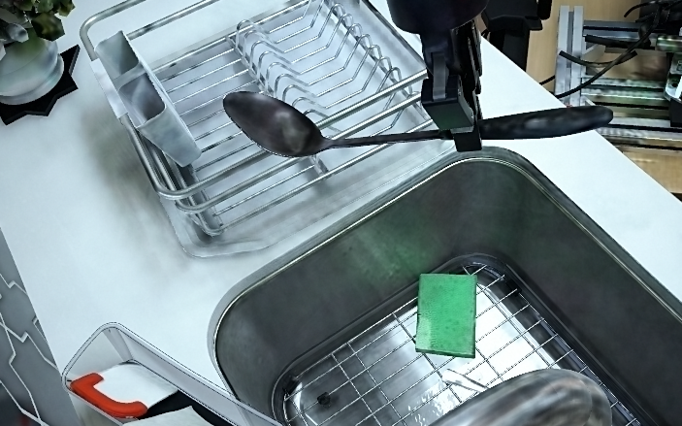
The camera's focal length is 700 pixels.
Operator: Measure how far the point at (4, 84) and the sink bottom grid at (450, 396) are from each other.
Options: 0.701 m | 0.373 m
Robot: 0.701 m
Operator: In the actual world, the metal dish rack at (406, 81) is how far from the green sponge at (436, 327)?
Options: 0.085 m | 0.174 m | 0.042 m | 0.355 m
Robot: 0.355 m
Operator: which one closer to camera, the metal spoon at (288, 122) or the green sponge at (436, 327)?
Options: the green sponge | the metal spoon
Robot: the metal spoon
Operator: how far away is the sink bottom grid at (450, 396) from the camera in this shot
Options: 1.430 m | 2.259 m | 0.905 m
Robot: 0.905 m
Operator: How far from the camera would you say the metal dish rack at (406, 81) is?
Options: 1.221 m | 0.720 m
Robot: 0.720 m
